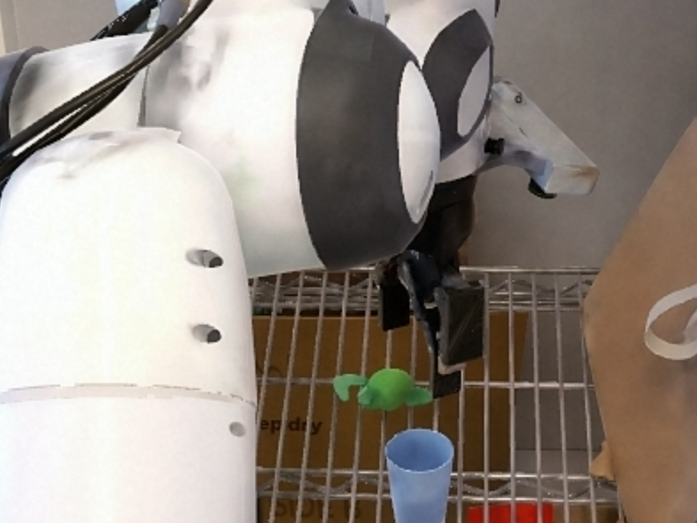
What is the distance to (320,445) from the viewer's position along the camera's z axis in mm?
2399

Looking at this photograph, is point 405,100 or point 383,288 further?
point 383,288

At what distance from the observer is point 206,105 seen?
892mm

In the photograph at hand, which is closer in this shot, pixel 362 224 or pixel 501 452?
pixel 362 224

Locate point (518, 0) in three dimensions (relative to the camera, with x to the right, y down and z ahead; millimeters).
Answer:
(190, -291, 2452)

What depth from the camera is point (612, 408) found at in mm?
1713

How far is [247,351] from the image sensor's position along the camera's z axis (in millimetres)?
837

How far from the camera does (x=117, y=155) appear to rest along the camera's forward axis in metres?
0.823

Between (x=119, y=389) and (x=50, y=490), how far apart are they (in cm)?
4.4

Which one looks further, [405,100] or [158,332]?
[405,100]

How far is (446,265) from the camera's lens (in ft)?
4.796

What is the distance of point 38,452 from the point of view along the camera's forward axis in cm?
79.1

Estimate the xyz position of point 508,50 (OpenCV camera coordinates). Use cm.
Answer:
(18.0, -23.9, 248.8)

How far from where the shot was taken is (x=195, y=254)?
0.821 metres

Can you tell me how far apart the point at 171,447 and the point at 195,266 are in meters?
0.070

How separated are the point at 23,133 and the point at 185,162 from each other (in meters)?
0.064

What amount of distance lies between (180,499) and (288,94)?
7.34 inches
